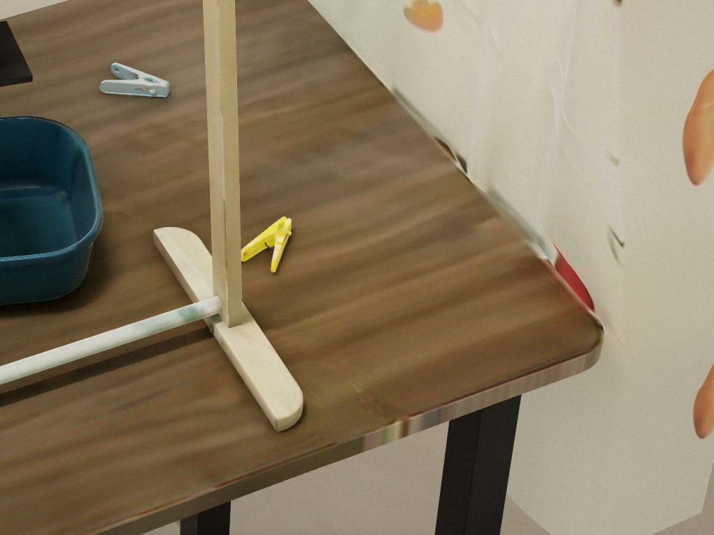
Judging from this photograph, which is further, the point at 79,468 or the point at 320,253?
the point at 320,253

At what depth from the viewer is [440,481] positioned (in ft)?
8.95

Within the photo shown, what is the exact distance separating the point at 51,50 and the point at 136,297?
0.32m

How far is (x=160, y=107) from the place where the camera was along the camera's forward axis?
2.01 meters

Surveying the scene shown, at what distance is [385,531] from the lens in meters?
2.67

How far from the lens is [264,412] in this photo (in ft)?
5.73

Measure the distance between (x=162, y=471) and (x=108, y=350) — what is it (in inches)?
5.10

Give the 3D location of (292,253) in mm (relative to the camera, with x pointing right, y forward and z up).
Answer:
(-50, 1883, 11)

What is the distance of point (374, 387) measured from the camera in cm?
177.7

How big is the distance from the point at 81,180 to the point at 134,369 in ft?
0.57

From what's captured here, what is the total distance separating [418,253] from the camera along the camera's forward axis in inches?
74.52

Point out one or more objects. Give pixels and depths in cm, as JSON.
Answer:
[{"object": "white clothespin", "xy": [142, 83], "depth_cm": 201.1}, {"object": "yellow clothespin", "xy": [281, 237], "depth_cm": 187.6}, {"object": "wooden clothesline stand", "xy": [199, 281], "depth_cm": 183.2}]

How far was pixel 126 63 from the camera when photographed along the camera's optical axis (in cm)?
205.2

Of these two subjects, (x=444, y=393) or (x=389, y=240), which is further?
(x=389, y=240)

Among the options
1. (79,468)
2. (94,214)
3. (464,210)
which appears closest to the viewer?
(79,468)

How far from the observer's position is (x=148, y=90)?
201.3cm

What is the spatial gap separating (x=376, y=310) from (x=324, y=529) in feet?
2.83

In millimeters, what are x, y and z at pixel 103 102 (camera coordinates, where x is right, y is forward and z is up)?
(-211, 2009, 137)
